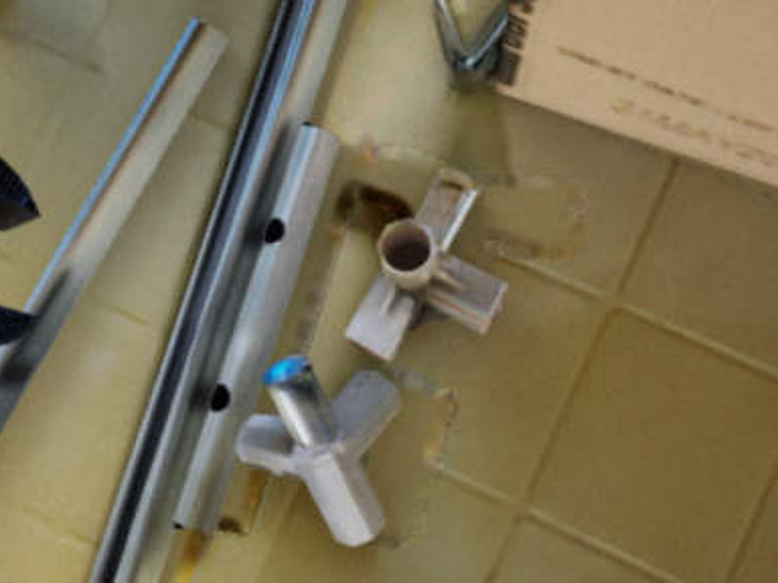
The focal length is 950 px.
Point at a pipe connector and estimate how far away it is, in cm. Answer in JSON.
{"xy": [448, 284], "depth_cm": 44.3}
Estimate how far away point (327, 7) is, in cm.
47.3
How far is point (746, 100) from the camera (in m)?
0.366
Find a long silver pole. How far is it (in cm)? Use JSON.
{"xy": [181, 92], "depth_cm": 47.6}
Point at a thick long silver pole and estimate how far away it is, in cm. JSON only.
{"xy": [300, 90], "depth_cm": 46.9}
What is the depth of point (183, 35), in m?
0.482
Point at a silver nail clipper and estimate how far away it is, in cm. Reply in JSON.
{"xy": [471, 53], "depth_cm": 47.5}
